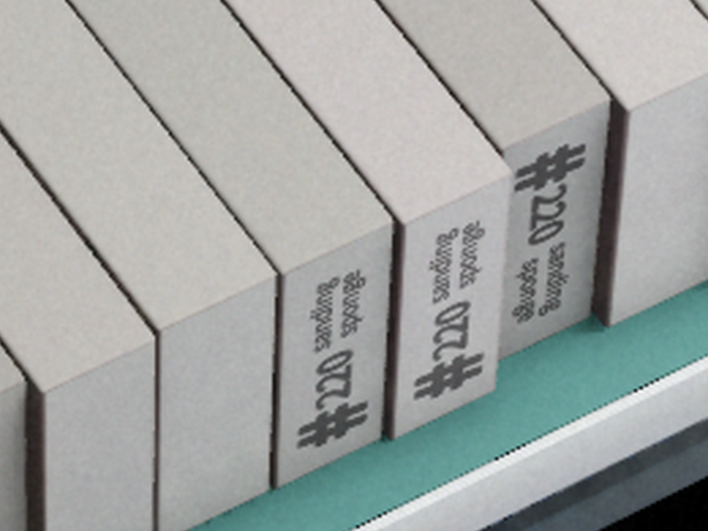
Q: At what distance from the camera does the spot at (464, 216) appear, in meters? Tell me briefly.
A: 1.28 metres, roughly.
Q: If I'm looking through this camera, how far away is the spot at (461, 216), in meters? Tell me briefly.
A: It's roughly 1.28 metres from the lens.
Q: Distance of the spot at (461, 216) relative to the spot at (668, 167), in meters? Tell me briefly.
A: Looks like 0.05 metres.
Q: Camera-to-spot at (668, 167) range, in meters? Tell me briefly.
A: 1.31 metres.
Q: The spot at (529, 145) is how far from the camera, in meters? Tell me briefly.
A: It's 1.29 metres away.
Q: How far from the camera would you say the spot at (333, 14) is, in meters? Tell me briefly.
A: It's 1.30 metres away.
